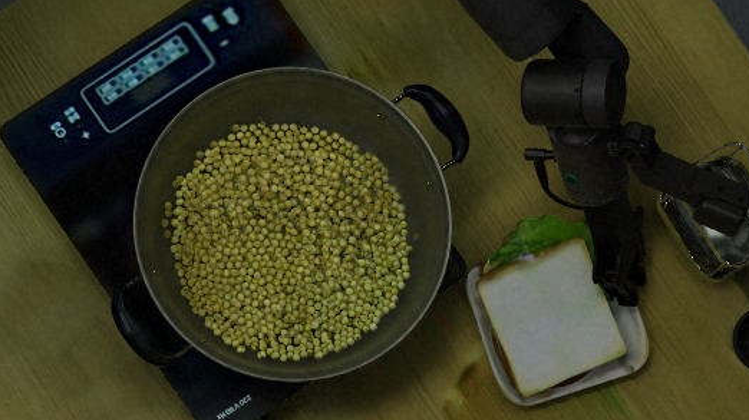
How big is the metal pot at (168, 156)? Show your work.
Physical size ≈ 27.8 cm
Edge pixels: (135, 201), (450, 249)
Size in pixels = √((450 − 135)² + (249 − 201)²) = 319 px
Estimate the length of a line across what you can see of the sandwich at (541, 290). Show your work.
Physical size ≈ 15.6 cm
Edge pixels: (519, 221), (572, 383)
Size in pixels = √((572 − 519)² + (383 − 221)²) = 170 px
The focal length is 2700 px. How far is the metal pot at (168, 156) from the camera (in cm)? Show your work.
Distance from the camera = focal length × physical size ÷ size in pixels = 2700 × 27.8 ÷ 319 = 235.3 cm
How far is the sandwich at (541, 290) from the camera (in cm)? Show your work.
Distance from the camera = focal length × physical size ÷ size in pixels = 2700 × 15.6 ÷ 170 = 247.8 cm
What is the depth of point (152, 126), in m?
2.431
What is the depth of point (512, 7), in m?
2.222
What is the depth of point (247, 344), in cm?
239.3
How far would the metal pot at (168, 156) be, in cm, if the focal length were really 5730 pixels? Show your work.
Distance from the camera = focal length × physical size ÷ size in pixels = 5730 × 27.8 ÷ 319 = 499.4 cm
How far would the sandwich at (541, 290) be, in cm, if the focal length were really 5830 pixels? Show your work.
Distance from the camera = focal length × physical size ÷ size in pixels = 5830 × 15.6 ÷ 170 = 535.0 cm
